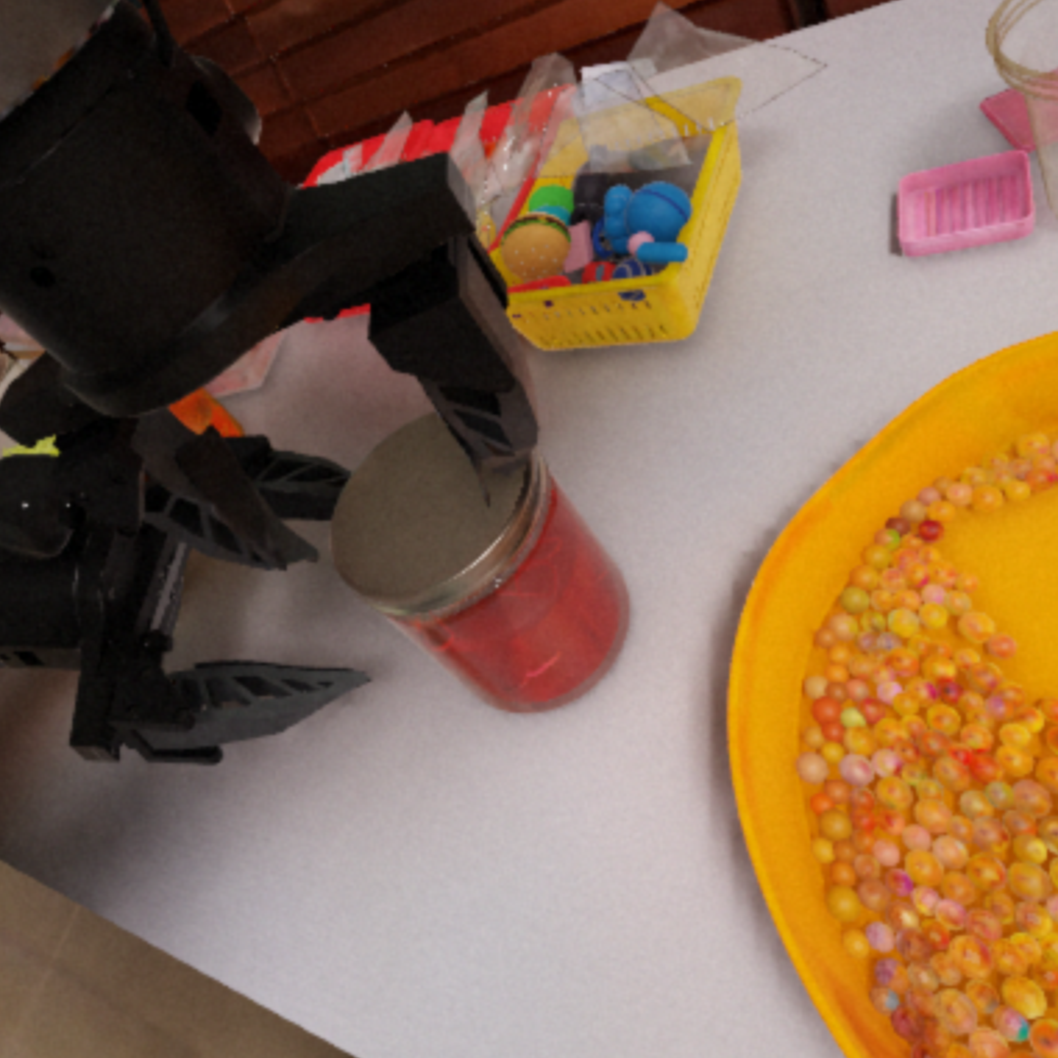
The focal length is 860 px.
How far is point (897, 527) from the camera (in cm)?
30.3
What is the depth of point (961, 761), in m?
0.25
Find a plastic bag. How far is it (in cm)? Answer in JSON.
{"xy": [747, 68], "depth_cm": 42.3}
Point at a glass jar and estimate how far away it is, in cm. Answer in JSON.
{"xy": [558, 574], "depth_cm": 29.8}
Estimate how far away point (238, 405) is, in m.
0.63
